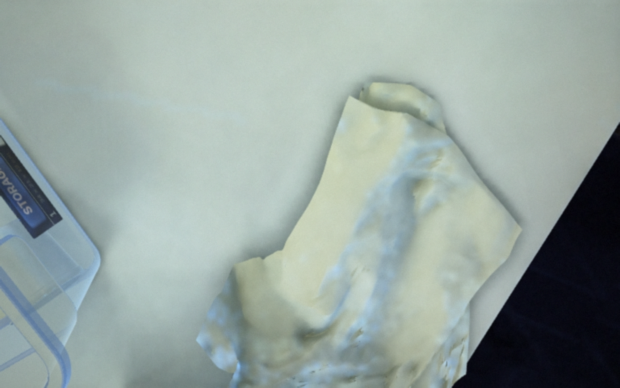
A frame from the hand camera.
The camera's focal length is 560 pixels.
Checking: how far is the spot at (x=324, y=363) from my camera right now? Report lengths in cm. 31.6cm
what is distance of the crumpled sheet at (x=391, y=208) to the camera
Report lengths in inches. 12.2in
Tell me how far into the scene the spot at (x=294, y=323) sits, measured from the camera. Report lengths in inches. 12.6in
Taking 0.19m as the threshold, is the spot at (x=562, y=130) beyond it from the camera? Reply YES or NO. YES
